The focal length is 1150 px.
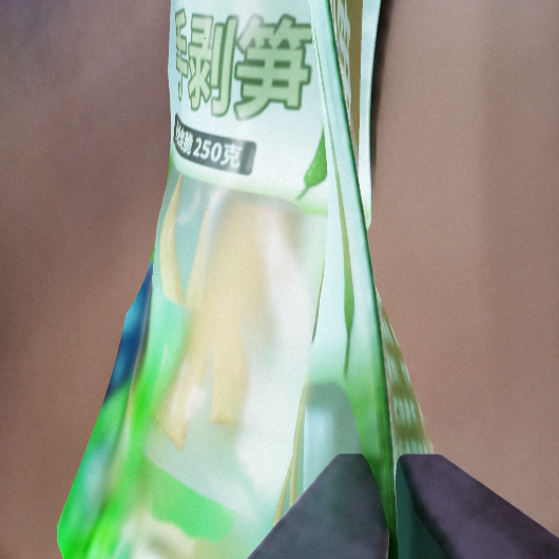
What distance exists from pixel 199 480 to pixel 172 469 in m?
0.01

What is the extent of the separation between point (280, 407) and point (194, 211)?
0.06 m

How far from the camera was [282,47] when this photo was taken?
0.32 m

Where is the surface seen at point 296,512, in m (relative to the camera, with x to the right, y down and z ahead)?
(0.001, 0.018, 0.088)

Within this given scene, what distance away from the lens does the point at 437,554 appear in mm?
84

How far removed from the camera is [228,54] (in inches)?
13.12

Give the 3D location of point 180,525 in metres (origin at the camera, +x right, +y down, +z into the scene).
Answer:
(-0.029, 0.072, 0.334)

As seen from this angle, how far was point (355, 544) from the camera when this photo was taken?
0.08 meters

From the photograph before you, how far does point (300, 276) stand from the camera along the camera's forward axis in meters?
0.32

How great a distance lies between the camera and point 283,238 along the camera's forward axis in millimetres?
324

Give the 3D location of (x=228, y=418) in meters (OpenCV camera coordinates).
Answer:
(-0.015, 0.040, 0.326)

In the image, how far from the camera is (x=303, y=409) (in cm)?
13.0

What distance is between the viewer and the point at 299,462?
0.13 metres

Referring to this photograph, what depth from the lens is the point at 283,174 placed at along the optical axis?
32.3 centimetres
